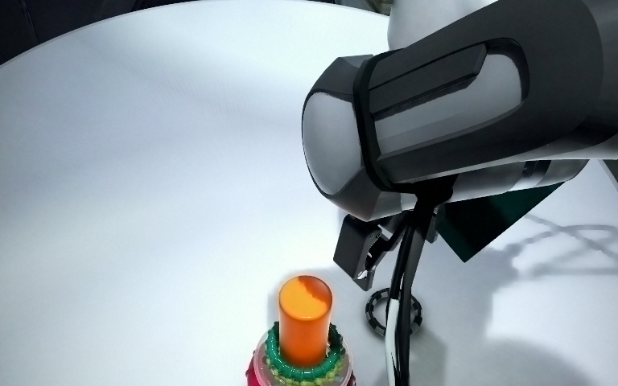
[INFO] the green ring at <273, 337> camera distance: 588 mm.
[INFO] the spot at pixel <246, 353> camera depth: 716 mm.
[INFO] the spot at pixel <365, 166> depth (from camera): 368 mm.
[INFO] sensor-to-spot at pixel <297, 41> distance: 1063 mm.
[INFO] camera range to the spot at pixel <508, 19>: 256 mm.
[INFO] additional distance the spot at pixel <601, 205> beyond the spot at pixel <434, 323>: 118 mm.
